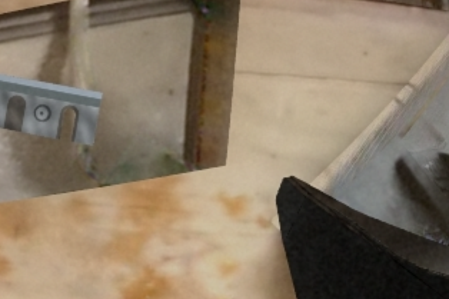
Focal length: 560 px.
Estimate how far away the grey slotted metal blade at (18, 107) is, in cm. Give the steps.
Physical span ≈ 2.7 cm
Edges: (14, 130), (24, 78)
Apparent span = √((24 − 14)² + (130 − 78)²) = 53 px
Distance from the camera = focal length × physical span / apparent span = 560 × 2.7 / 53 = 28.5 cm
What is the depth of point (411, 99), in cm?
30.8
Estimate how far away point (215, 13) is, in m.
0.293
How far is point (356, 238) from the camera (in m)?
0.099
